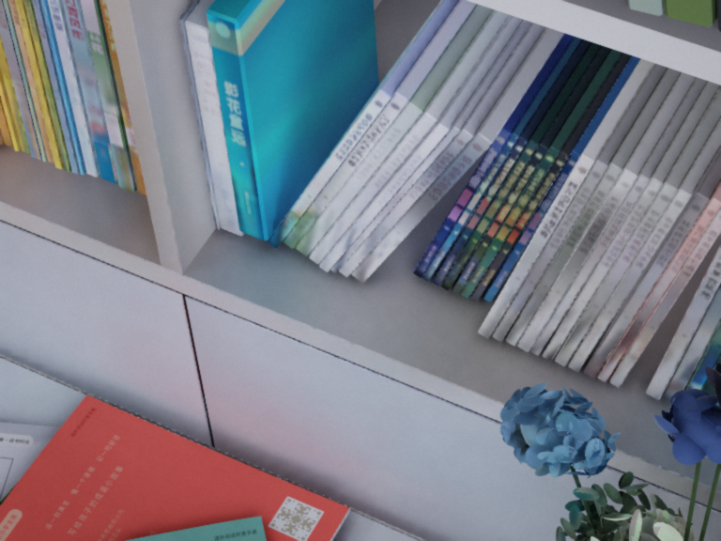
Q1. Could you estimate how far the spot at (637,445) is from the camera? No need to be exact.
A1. Depth: 1.4 meters.

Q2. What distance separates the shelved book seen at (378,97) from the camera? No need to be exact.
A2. Looks like 1.3 meters.

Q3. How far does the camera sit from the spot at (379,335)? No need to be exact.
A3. Close to 1.4 meters.

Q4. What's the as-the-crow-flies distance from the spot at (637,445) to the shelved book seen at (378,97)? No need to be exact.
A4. Somewhere around 0.3 meters.

